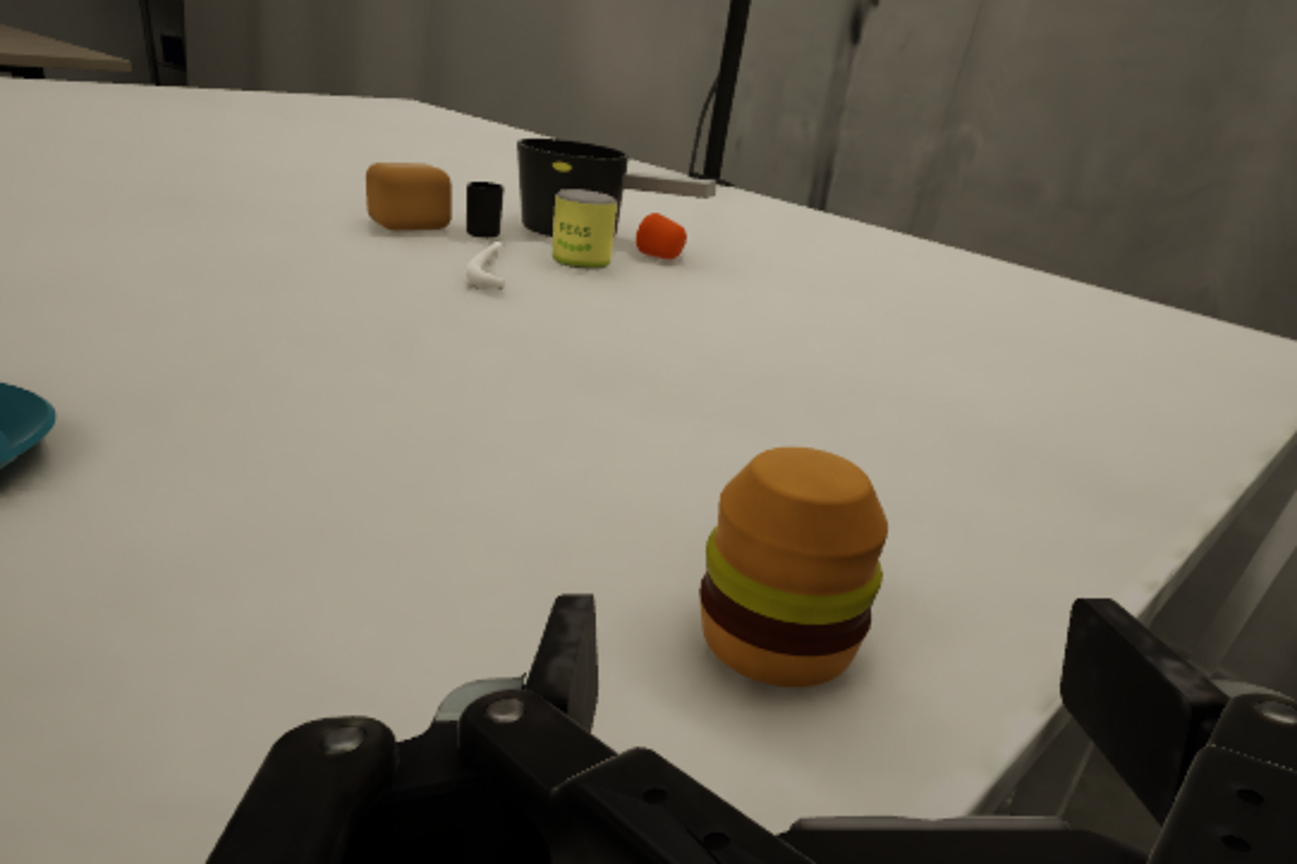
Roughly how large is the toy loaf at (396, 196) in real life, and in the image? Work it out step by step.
Actual size ≈ 6.4 cm
Edges: (366, 196), (452, 196)
Size in the image = 452 - 366 = 86 px
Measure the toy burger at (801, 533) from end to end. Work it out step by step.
Actual size ≈ 6.9 cm
Edges: (764, 682), (822, 450)
Size in the image = √((822 - 764)² + (682 - 450)²) = 239 px
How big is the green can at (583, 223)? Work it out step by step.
Actual size ≈ 5.6 cm
Edges: (579, 267), (587, 191)
Size in the image = √((587 - 579)² + (267 - 191)²) = 76 px
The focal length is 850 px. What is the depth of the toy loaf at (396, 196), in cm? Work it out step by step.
Distance from the camera = focal length × actual size / size in the image = 850 × 6.4 / 86 = 63.3 cm
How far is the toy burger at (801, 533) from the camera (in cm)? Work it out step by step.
Distance from the camera = focal length × actual size / size in the image = 850 × 6.9 / 239 = 24.5 cm
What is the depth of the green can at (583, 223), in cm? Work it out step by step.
Distance from the camera = focal length × actual size / size in the image = 850 × 5.6 / 76 = 62.6 cm
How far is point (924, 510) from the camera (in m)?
0.36
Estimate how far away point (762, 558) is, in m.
0.23
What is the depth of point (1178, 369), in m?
0.61
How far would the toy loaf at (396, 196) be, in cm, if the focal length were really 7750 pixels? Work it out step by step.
Distance from the camera = focal length × actual size / size in the image = 7750 × 6.4 / 86 = 576.7 cm
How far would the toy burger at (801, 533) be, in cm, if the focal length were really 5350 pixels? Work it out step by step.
Distance from the camera = focal length × actual size / size in the image = 5350 × 6.9 / 239 = 154.5 cm
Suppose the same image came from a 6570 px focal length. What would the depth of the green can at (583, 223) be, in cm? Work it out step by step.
Distance from the camera = focal length × actual size / size in the image = 6570 × 5.6 / 76 = 484.1 cm
